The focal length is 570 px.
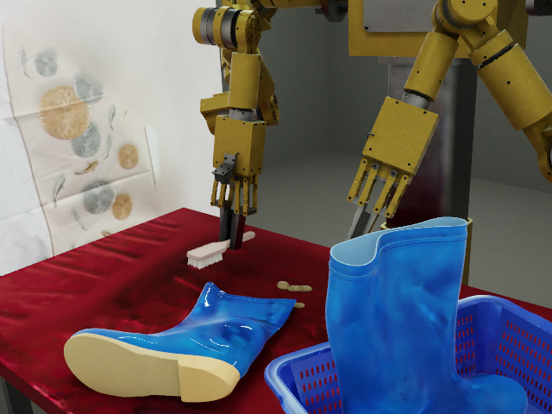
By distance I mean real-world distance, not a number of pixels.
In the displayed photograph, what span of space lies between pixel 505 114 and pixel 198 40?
51.3cm

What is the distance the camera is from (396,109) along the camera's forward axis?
857 mm

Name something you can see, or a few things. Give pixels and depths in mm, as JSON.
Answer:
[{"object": "pink brush", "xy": [206, 254], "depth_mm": 996}, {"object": "blue plastic basket", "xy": [489, 328], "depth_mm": 761}, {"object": "blue garden boot", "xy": [369, 323], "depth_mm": 558}]

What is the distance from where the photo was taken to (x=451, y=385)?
62.5 cm

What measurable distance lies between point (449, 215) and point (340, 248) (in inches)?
28.78

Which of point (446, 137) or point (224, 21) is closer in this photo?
point (224, 21)

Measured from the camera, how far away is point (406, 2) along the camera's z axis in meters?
1.092

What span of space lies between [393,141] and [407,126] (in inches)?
1.15

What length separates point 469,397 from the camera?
0.642 m

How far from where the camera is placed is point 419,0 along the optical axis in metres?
1.075

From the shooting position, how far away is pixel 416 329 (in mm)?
593

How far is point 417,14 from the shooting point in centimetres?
108.5

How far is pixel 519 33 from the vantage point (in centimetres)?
110.2

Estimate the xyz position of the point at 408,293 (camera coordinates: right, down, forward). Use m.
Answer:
(0.135, 0.089, 0.587)

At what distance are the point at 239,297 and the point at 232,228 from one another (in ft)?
0.436

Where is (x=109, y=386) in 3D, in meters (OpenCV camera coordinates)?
(-0.225, 0.242, 0.774)

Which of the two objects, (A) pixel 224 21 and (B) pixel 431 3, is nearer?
(A) pixel 224 21

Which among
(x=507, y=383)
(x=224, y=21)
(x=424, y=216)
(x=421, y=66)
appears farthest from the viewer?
(x=424, y=216)
